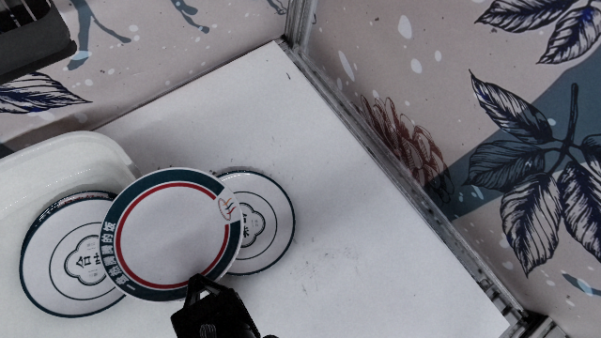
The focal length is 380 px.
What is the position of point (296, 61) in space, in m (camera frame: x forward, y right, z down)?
(0.843, -0.009, -0.239)

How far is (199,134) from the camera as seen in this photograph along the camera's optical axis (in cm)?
69.4

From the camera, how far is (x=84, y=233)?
0.59 metres

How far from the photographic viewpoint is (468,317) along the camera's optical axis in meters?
0.64

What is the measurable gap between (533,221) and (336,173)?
0.32 m

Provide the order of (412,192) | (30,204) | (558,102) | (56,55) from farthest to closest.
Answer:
(412,192) > (30,204) > (558,102) > (56,55)

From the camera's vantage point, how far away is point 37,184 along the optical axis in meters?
0.60

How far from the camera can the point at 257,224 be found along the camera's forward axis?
2.104 feet

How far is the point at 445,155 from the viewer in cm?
64.3

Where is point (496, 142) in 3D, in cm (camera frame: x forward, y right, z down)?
(53.1, 27.5, -3.8)

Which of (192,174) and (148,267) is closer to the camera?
(148,267)

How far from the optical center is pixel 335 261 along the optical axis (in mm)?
643

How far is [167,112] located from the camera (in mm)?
702

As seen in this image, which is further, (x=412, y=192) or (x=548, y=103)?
(x=412, y=192)

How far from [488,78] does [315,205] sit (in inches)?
13.34

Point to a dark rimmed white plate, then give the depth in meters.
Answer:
[200, 219], 0.503 meters

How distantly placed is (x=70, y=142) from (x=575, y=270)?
766 millimetres

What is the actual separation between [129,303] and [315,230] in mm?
313
